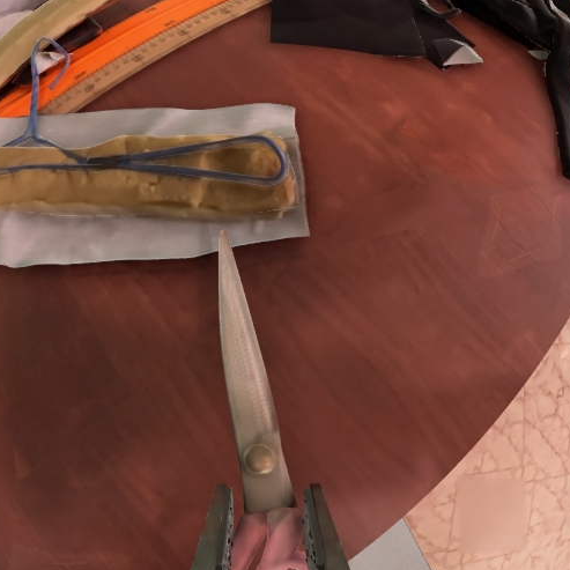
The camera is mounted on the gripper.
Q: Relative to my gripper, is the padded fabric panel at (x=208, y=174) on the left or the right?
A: left
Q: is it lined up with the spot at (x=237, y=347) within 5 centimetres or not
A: no
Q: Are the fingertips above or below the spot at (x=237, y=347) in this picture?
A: below
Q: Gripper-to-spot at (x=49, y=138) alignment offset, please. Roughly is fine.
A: left: 17 centimetres, up: 19 centimetres
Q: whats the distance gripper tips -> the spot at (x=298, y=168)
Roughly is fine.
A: approximately 20 centimetres
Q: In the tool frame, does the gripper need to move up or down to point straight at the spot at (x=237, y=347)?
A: up
